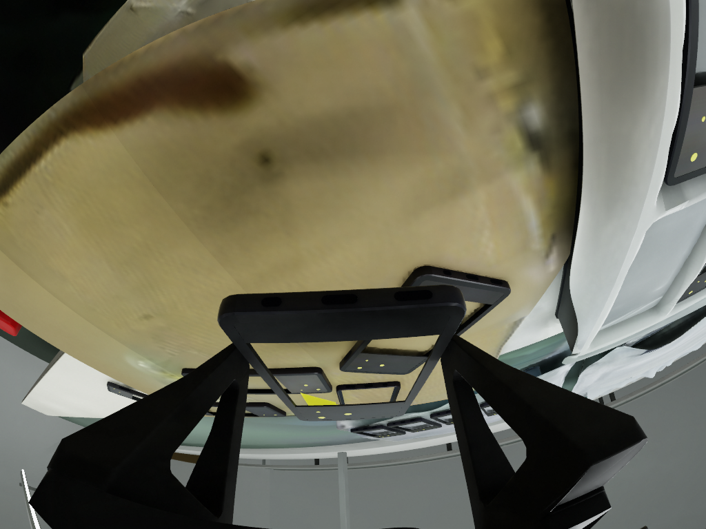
Which object lies further away from the lens, the spot at pixel (507, 412) or the spot at pixel (186, 284)?
[A] the spot at pixel (507, 412) [B] the spot at pixel (186, 284)
=> B
How far from the spot at pixel (186, 284) is the spot at pixel (304, 448)?
[A] 132 cm [B] 75 cm
=> A
Kindly provide the distance between the spot at pixel (507, 412) and the spot at pixel (513, 55).
[A] 18 cm [B] 11 cm
=> B
Give the 3D distance separating the spot at pixel (327, 204) and the spot at pixel (334, 432).
[A] 89 cm [B] 15 cm [C] 49 cm [D] 27 cm
=> A
Give me the depth of the spot at pixel (327, 204).
[A] 10 cm [B] 21 cm [C] 14 cm [D] 6 cm
=> C
how far away is the spot at pixel (162, 182) from the camera in this shot
[A] 12 cm [B] 22 cm
=> A
Depth of the spot at pixel (334, 432) from the viewer?
[A] 204 cm [B] 86 cm [C] 56 cm [D] 133 cm
=> B
